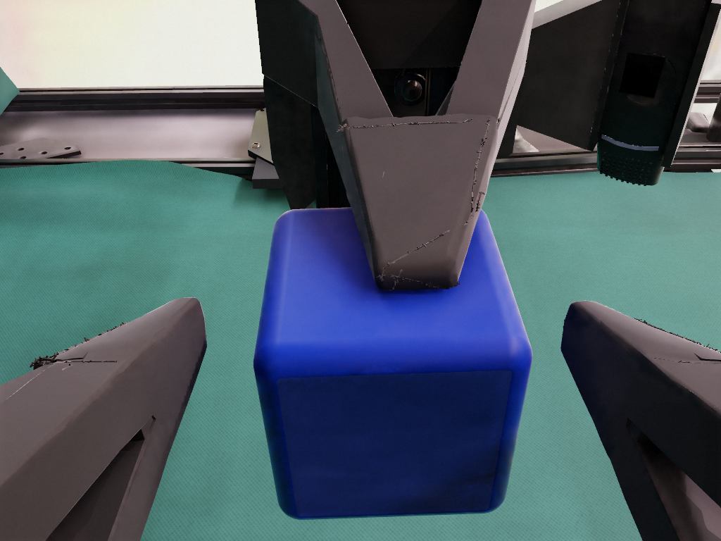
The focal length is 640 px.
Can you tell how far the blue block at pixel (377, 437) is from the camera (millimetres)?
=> Around 95mm
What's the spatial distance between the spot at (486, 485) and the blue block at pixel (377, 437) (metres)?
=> Around 0.022m
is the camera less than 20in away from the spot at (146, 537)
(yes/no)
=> Yes
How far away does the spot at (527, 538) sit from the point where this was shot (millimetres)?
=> Around 301mm
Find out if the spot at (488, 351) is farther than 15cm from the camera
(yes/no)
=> No
